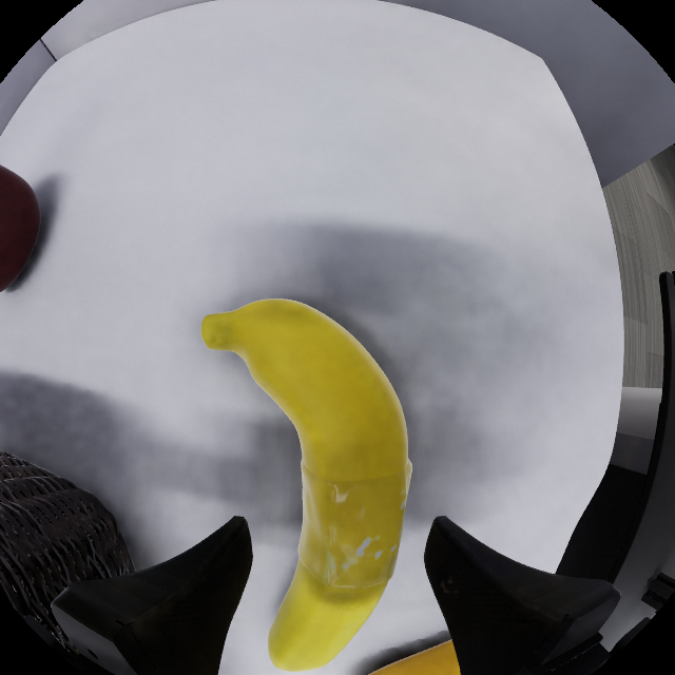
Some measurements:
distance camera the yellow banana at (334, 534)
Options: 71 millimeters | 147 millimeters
71 millimeters
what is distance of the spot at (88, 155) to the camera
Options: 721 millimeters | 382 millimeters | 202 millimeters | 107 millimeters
107 millimeters
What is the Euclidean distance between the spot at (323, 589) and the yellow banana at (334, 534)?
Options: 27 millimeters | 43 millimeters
27 millimeters
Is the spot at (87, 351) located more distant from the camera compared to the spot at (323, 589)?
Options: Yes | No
Yes
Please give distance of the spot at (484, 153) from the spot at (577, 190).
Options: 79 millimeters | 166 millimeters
79 millimeters
